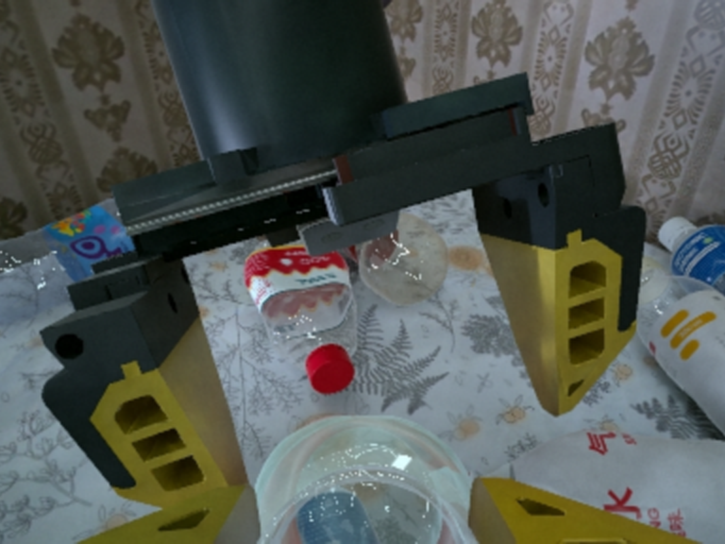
**Can you measure the spot at column 293, row 87 to the spot at column 146, row 97? (in centimeters) Just the number.**
56.8

**Give the 3D distance separating the spot at column 16, row 531 and the spot at column 505, row 492. (in centimeters) Just the number.**
35.6

**how far past the spot at column 505, row 492 is the spot at column 38, row 352, depth-wise
(in centimeters) Just the number.**
37.2

**So how far away from us is the spot at column 644, row 497 in this picture? (in centimeters) Just the number.**
28.3

**Depth reading at the spot at column 146, row 97? (in centimeters) Just the number.**
62.5

**I want the one farther from the camera, the spot at column 16, row 531 or the spot at column 293, row 87.**
spot at column 16, row 531

